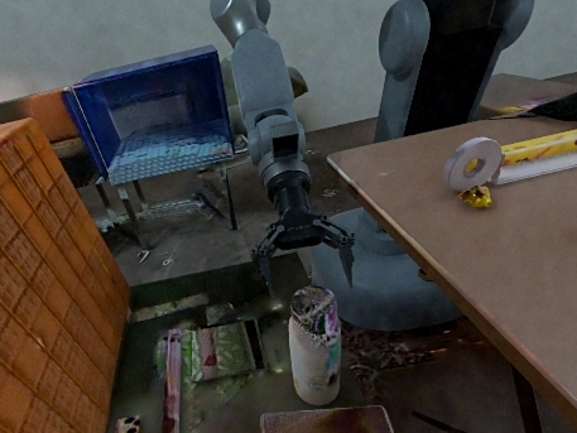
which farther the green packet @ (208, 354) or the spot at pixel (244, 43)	spot at pixel (244, 43)
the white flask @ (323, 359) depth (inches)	16.7
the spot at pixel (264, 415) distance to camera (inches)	13.5
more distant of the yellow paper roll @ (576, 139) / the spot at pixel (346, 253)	yellow paper roll @ (576, 139)
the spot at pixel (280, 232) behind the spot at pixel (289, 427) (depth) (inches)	6.0
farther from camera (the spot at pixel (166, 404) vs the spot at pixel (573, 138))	spot at pixel (573, 138)
